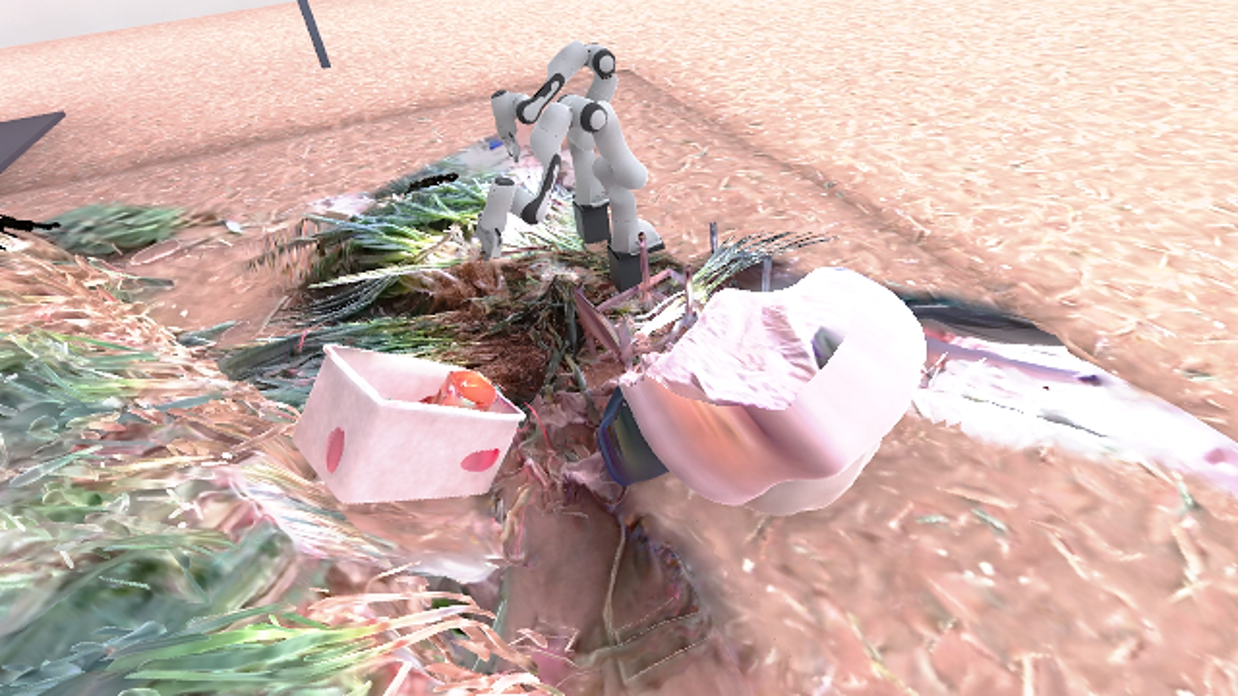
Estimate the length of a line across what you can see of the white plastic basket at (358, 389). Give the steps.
Actual size ≈ 58.6 cm
Opposite edges: (300, 416), (506, 453)
Apparent size = √((506 − 300)² + (453 − 416)²) = 209 px
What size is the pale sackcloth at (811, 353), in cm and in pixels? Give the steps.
Actual size ≈ 84.4 cm
Opposite edges: (685, 483), (879, 284)
Apparent size = √((879 − 685)² + (483 − 284)²) = 278 px
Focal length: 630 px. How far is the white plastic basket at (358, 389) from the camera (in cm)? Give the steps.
Distance from the camera = focal length × actual size ÷ apparent size = 630 × 58.6 ÷ 209 = 176.6 cm
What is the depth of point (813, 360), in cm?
166.7
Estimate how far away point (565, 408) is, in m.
2.24
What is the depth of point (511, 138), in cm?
272.0
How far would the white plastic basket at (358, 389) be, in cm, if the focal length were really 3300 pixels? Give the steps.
Distance from the camera = focal length × actual size ÷ apparent size = 3300 × 58.6 ÷ 209 = 925.3 cm
